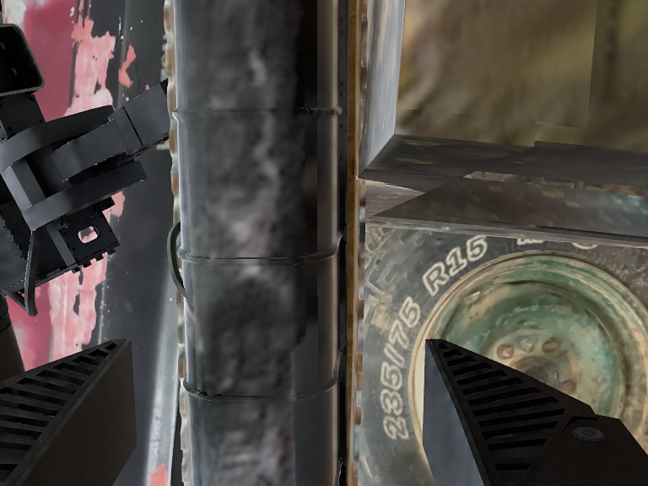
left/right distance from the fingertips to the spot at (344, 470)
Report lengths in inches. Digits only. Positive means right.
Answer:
+0.7
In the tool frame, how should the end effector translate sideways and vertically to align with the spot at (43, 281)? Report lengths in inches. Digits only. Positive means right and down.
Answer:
-7.4, +2.3
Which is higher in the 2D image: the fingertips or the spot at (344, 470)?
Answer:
the fingertips
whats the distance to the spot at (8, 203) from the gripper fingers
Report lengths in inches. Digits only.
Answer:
15.9
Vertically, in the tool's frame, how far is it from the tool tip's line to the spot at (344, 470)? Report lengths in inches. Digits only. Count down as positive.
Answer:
+1.2
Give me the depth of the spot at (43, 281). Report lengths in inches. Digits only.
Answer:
20.3
